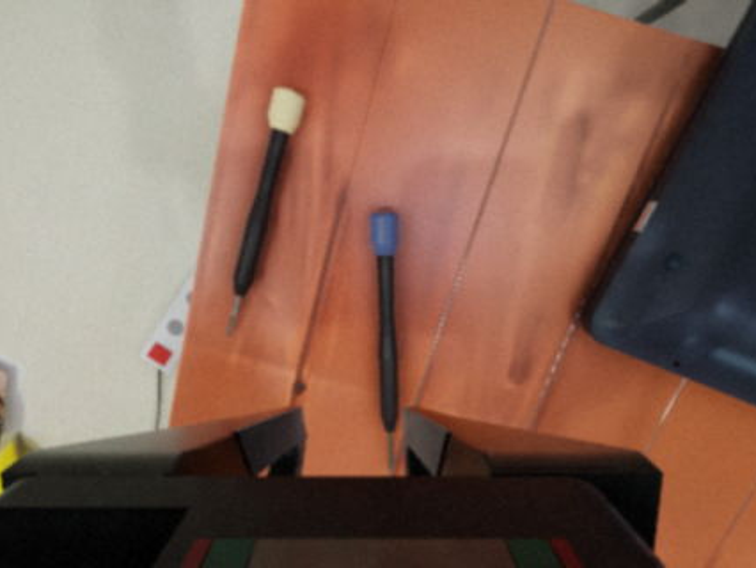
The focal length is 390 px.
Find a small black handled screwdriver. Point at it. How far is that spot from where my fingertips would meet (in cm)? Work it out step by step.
Where the fingertips would meet: at (353, 427), depth ≈ 12.3 cm
Small black handled screwdriver: at (385, 251), depth ≈ 16.6 cm
Ahead = object depth - fingertip depth = 16.6 - 12.3 = 4.3 cm
Right of the fingertips ≈ 1.2 cm
Down from the fingertips ≈ -5.9 cm
Total distance = √(ahead² + right² + down²) = √(4.3² + 1.2² + (-5.9)²) = 7.4 cm
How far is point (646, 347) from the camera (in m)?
0.166
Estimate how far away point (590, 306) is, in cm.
17.2
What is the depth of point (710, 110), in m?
0.148
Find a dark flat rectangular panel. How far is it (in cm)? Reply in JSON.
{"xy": [687, 130], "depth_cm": 15.5}
